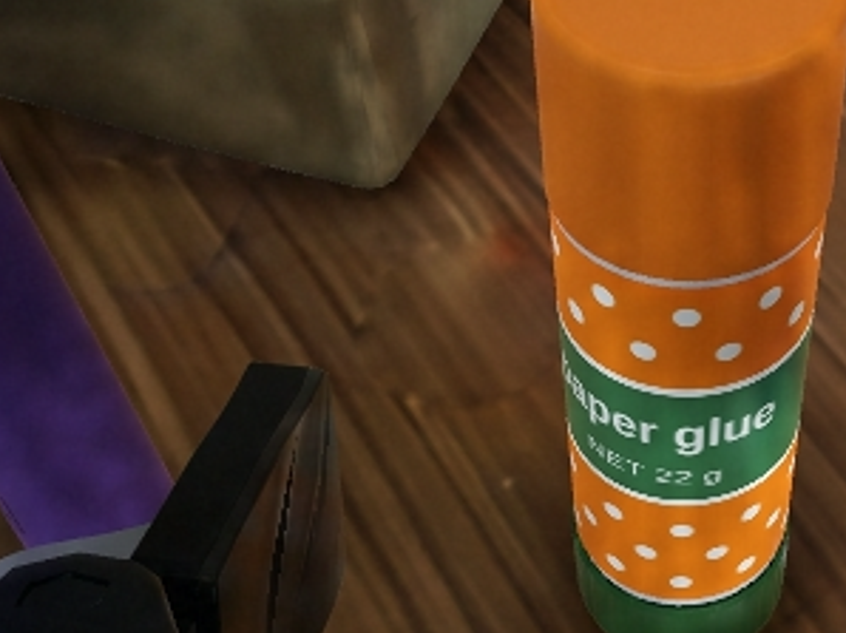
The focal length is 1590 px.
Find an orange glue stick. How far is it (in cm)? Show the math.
Location: (654, 427)
Edge pixels: (568, 436), (797, 440)
Size in pixels = sqrt((797 - 568)**2 + (440 - 436)**2) = 229 px
Real size ~ 2.5 cm
Distance = focal length * real size / size in pixels = 1590 * 2.5 / 229 = 17.4 cm
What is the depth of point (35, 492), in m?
0.179
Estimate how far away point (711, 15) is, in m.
0.127
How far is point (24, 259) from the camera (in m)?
0.157
